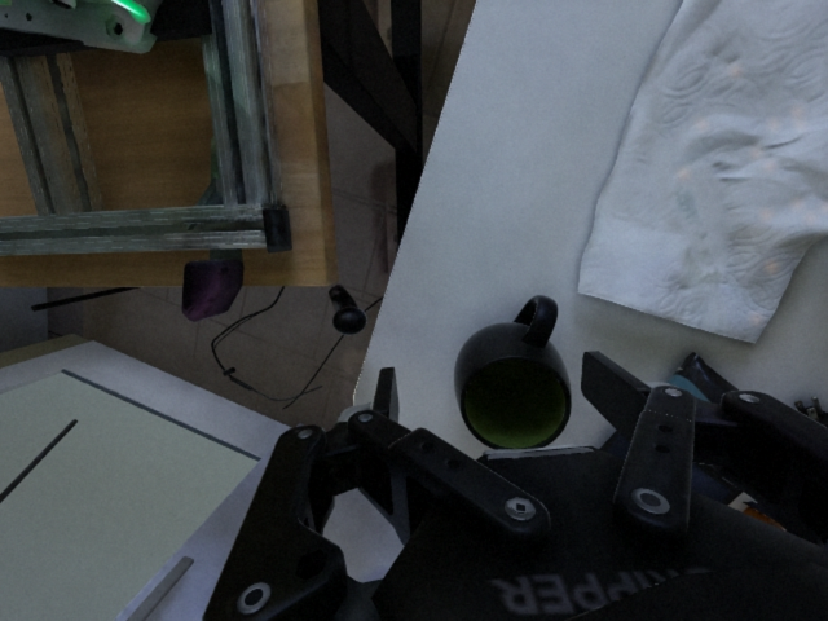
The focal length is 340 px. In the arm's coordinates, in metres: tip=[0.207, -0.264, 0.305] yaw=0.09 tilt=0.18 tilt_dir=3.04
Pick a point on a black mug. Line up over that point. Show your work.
Black mug: pixel (511, 395)
Going straight down, the gripper lands at: (478, 289)
Offset right in the picture ≈ 0.032 m
Offset up in the picture ≈ -0.116 m
Picture right, in the arm's axes = (cos(yaw), sin(yaw)) = (cos(0.09), sin(0.09)) = (0.996, 0.090)
Picture up, in the arm's axes = (-sin(yaw), cos(yaw)) = (-0.090, 0.996)
Move = offset right × picture right + offset up × picture up = 0.032 × (0.996, 0.090) + (-0.116) × (-0.090, 0.996) = (0.042, -0.113) m
Target = tip + move = (0.207, -0.264) + (0.042, -0.113) = (0.249, -0.377) m
Length of the move = √(0.042² + (-0.113)²) = 0.121 m
Lined up before the move (within 0.02 m)? 0.121 ≥ 0.02, so no
